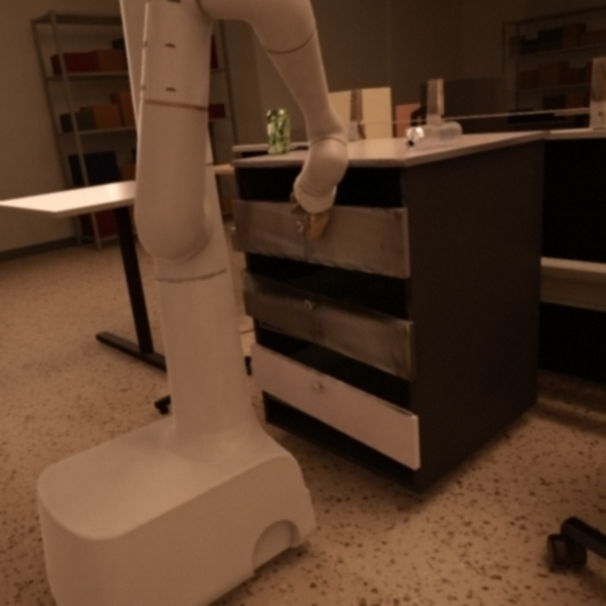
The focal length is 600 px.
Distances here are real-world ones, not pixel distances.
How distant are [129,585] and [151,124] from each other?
31.48 inches

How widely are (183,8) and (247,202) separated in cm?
71.3

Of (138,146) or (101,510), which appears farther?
(101,510)

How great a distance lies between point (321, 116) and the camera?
1108 mm

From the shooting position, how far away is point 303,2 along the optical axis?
0.89 m

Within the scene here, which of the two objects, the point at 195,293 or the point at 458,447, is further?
the point at 458,447

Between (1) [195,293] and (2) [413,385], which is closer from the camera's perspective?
(1) [195,293]

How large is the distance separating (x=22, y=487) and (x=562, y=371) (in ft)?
5.52

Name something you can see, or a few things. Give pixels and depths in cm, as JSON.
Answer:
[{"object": "office chair", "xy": [581, 534], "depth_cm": 122.6}, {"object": "drawer", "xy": [318, 301], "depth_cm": 149.8}, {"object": "green drink can", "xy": [276, 125], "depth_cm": 162.0}]

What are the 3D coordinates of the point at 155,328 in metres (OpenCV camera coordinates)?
(-0.751, 0.130, 3.033)

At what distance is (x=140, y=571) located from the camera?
107.6 cm

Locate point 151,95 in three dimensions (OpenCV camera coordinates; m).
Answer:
(-0.241, -0.330, 0.951)

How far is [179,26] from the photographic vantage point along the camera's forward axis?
920 mm

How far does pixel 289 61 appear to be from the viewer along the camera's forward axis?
0.96 m

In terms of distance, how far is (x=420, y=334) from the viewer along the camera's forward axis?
4.411 ft

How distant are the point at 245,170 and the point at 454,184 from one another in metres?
0.59

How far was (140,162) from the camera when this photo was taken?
990 millimetres

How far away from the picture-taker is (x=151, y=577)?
109.1 cm
